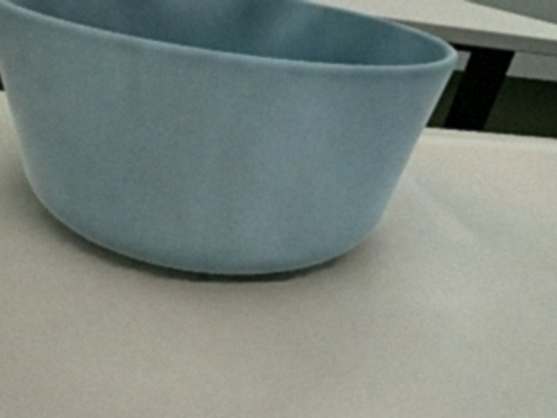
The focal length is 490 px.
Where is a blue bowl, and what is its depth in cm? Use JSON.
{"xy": [163, 131], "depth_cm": 8.5}
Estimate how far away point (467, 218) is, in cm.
15.6
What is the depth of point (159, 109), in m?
0.083
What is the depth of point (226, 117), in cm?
8.3
